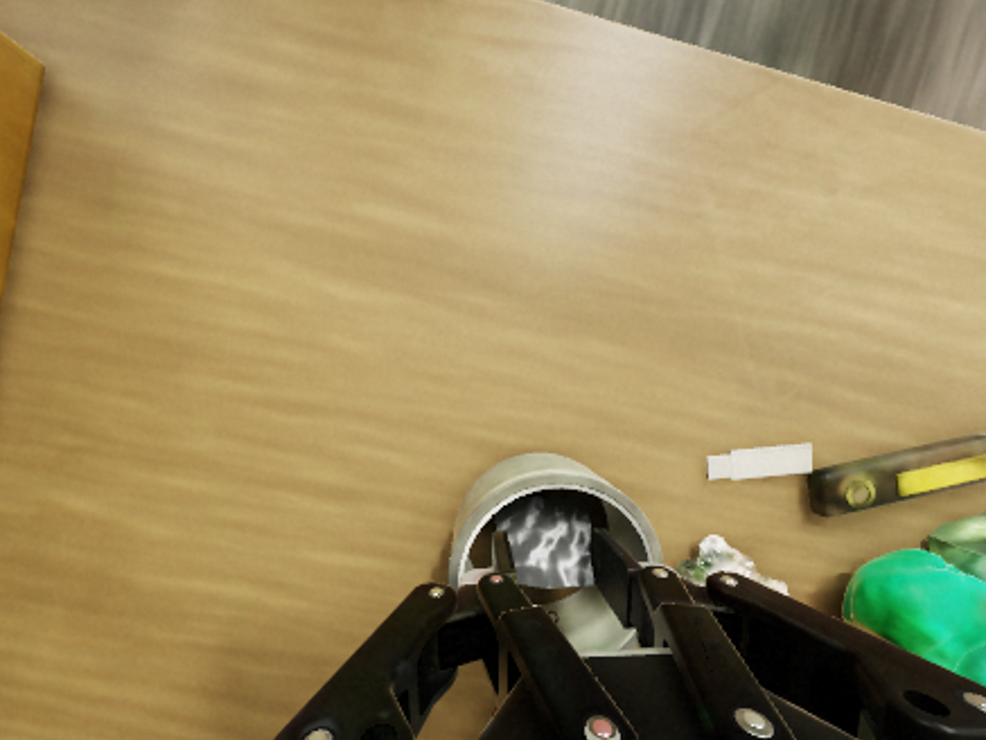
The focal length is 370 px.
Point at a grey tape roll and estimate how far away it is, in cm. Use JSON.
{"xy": [506, 483], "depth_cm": 14.8}
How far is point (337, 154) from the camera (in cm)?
17.5
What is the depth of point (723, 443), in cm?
19.6
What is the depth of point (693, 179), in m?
0.182
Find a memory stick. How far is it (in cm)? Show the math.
Location: (797, 463)
Endpoints: (706, 467), (812, 457)
Apparent size = sqrt((812 - 706)^2 + (467 - 457)^2) = 106 px
Physical size: about 5.6 cm
Distance = focal length * physical size / apparent size = 370 * 5.6 / 106 = 19.5 cm
